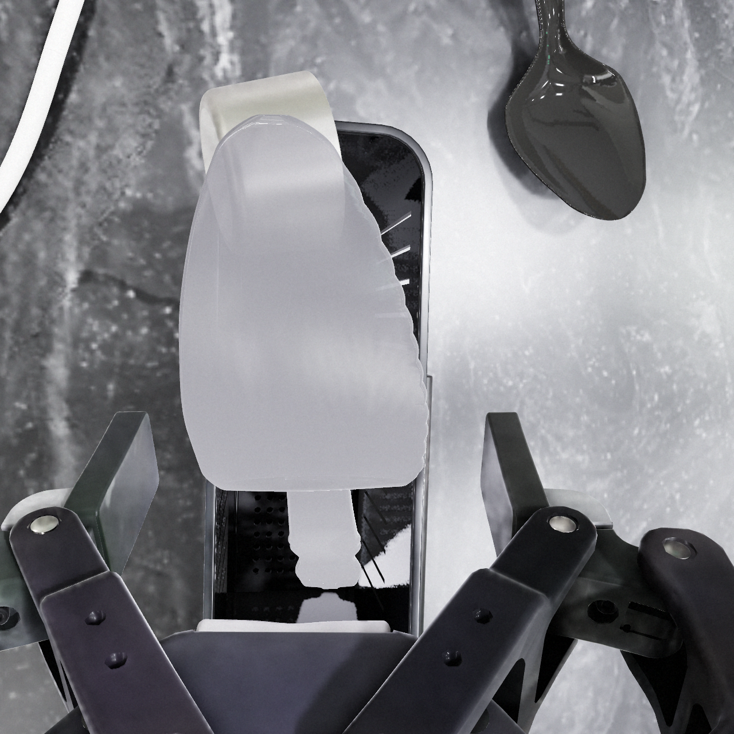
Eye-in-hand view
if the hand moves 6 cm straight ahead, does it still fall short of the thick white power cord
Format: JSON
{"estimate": true}
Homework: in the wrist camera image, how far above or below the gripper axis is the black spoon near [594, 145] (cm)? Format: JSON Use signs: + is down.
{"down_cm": -3.4}
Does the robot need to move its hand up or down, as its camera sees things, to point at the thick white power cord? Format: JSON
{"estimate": "up"}
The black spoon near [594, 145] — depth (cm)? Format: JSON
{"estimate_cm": 32.1}
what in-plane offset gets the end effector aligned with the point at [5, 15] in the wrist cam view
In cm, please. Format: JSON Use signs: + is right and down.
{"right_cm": -12.7, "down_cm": -8.6}
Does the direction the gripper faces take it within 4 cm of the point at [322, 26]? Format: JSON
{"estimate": false}
